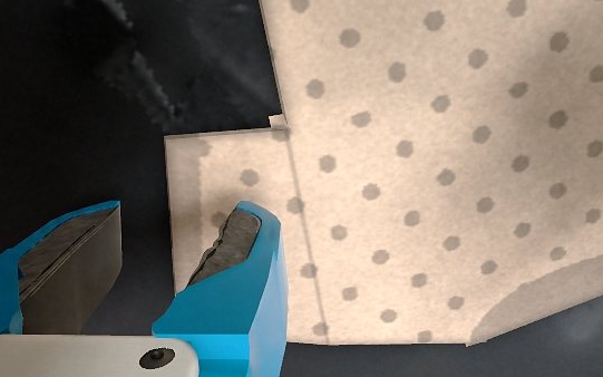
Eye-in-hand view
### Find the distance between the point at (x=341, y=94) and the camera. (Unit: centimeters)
20.2 cm

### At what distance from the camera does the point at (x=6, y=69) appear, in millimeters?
193 mm

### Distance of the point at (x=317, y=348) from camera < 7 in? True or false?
false

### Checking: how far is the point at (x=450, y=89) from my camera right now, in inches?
8.1 in

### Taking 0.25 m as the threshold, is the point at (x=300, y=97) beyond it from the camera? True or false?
false

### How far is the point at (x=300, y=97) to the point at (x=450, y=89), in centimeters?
6.6 cm

